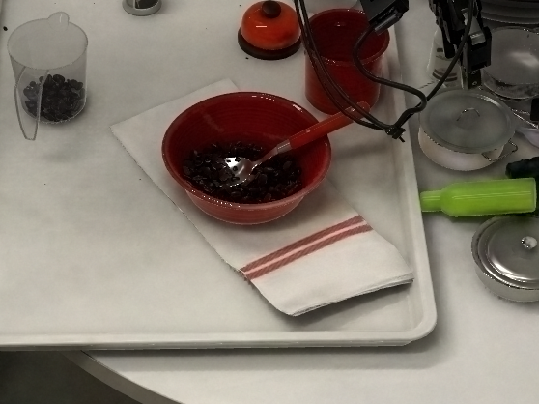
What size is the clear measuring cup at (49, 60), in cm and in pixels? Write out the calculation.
Physical size ≈ 10.8 cm
Edges: (43, 18), (59, 122)
Size in the image = √((59 − 43)² + (122 − 18)²) = 105 px
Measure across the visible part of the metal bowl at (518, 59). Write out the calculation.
Physical size ≈ 8.4 cm
Edges: (523, 27), (523, 101)
Size in the image = 101 − 27 = 74 px
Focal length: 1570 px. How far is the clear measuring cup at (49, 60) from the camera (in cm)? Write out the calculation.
Depth = focal length × physical size ÷ size in the image = 1570 × 10.8 ÷ 105 = 161.5 cm
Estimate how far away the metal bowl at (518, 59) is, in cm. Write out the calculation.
Depth = focal length × physical size ÷ size in the image = 1570 × 8.4 ÷ 74 = 178.2 cm
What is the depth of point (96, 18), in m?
1.742
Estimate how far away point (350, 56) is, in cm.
168.5
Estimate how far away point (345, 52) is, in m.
1.682
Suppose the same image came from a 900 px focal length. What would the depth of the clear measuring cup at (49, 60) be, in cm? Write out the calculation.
Depth = focal length × physical size ÷ size in the image = 900 × 10.8 ÷ 105 = 92.6 cm
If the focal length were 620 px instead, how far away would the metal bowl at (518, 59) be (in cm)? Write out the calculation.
Depth = focal length × physical size ÷ size in the image = 620 × 8.4 ÷ 74 = 70.4 cm
